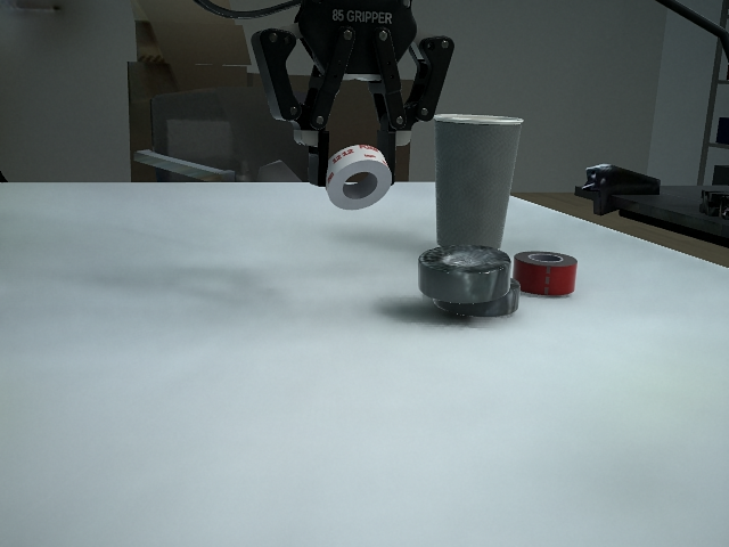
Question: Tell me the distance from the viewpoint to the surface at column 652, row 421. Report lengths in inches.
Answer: about 16.7 inches

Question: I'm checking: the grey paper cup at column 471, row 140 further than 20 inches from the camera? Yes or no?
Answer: yes

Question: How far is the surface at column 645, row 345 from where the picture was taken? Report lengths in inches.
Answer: about 21.5 inches

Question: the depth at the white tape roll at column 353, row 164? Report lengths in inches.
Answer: about 20.8 inches

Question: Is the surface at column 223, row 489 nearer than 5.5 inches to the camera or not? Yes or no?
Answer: no

